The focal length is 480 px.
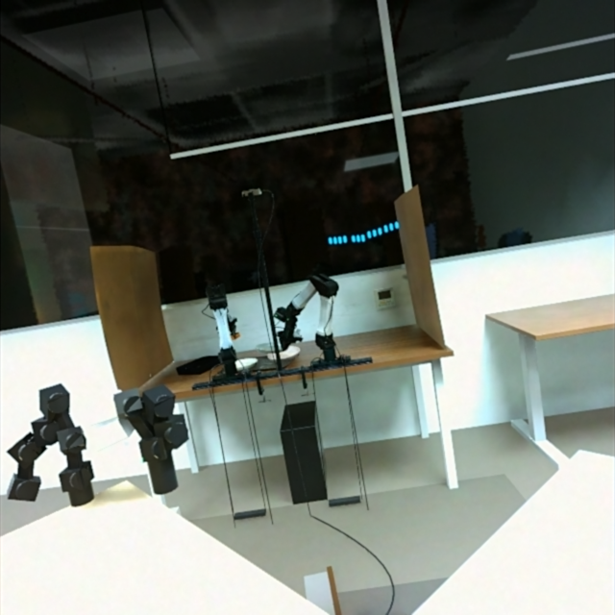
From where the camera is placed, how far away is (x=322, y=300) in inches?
90.12

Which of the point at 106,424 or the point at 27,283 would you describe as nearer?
the point at 106,424

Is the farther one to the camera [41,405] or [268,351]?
[268,351]

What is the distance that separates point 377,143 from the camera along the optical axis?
118.08 inches

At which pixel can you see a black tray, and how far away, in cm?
[192,369], 269.4 cm

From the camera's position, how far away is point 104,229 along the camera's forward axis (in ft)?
10.278

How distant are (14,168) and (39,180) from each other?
17.5 centimetres

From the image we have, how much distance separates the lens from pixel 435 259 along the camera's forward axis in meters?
3.071

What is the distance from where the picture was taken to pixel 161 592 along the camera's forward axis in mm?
941

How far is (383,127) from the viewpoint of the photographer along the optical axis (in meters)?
2.985

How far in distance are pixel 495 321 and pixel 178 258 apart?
2021 millimetres

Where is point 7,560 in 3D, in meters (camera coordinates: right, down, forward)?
(-0.715, 0.603, 1.148)

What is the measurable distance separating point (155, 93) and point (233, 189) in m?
0.761

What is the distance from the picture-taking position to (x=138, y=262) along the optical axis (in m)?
2.844

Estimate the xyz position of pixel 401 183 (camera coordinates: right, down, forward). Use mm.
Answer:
(587, -780, 3025)

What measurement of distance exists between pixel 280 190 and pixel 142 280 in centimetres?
101.1

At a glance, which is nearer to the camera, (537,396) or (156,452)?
(156,452)

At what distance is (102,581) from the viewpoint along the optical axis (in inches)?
39.59
